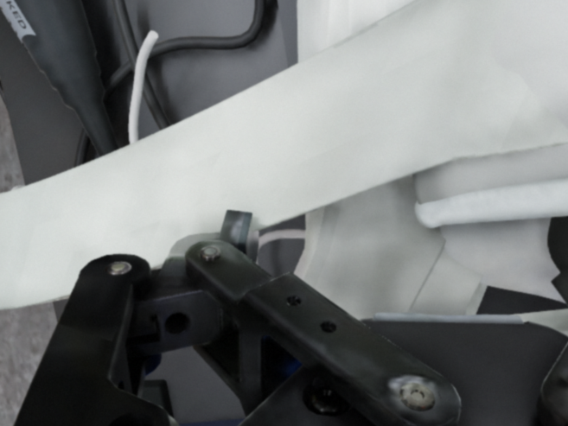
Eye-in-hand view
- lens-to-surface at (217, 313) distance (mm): 119
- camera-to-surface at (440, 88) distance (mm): 126
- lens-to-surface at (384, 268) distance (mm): 153
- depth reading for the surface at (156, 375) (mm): 302
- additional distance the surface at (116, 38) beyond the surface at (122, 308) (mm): 167
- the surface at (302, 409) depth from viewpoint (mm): 82
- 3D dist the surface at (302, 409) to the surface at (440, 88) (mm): 82
